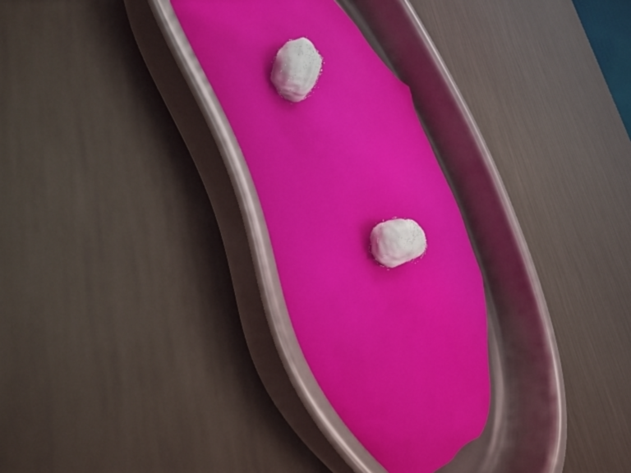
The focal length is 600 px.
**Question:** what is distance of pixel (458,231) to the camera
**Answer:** Roughly 0.206 m

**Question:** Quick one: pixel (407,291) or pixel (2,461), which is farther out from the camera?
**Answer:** Pixel (407,291)

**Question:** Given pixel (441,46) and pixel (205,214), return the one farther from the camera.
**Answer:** Pixel (441,46)

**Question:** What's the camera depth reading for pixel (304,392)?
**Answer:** Roughly 0.108 m

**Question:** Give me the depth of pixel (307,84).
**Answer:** Roughly 0.161 m

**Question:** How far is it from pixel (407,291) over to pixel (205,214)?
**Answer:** Roughly 0.067 m

